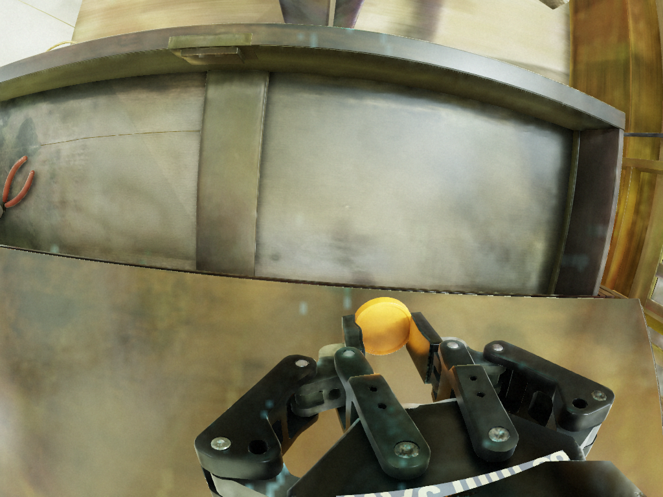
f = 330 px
How far is the red pliers @ (14, 170) from where the picture was taken?
=> 31.6 cm, roughly.
Which sits in front relative to the camera, point (332, 228) or point (177, 270)?
=> Point (177, 270) is nearer the lens.
Point (332, 228) from the red pliers @ (14, 170), distance?
=> Best guess: 47.2 cm.
Quick one: depth of point (160, 387)?
=> Its depth is about 19.4 cm.
Pick the farther one: point (402, 261) or point (543, 419).
=> Point (402, 261) is more distant.
Give the depth of point (412, 94) relative to the camera.
=> That's 33.5 cm.
